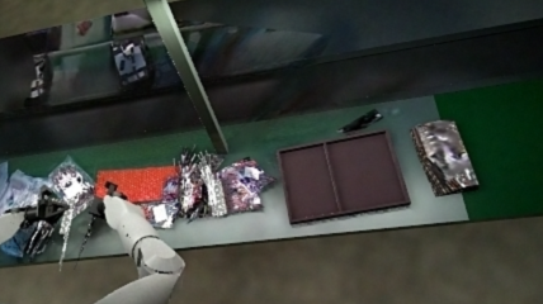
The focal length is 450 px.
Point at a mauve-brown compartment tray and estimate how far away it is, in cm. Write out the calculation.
Pixel: (369, 158)
Edges: (283, 187), (399, 166)
Span in the image = √((399 - 283)² + (187 - 166)²) = 118 px
Real span ≈ 40.1 cm
Depth = focal length · real span / span in the image = 450 · 40.1 / 118 = 152.9 cm
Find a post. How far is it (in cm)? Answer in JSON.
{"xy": [182, 56], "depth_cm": 122.9}
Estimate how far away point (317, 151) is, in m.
1.67
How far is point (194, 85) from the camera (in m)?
1.35
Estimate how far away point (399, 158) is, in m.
1.59
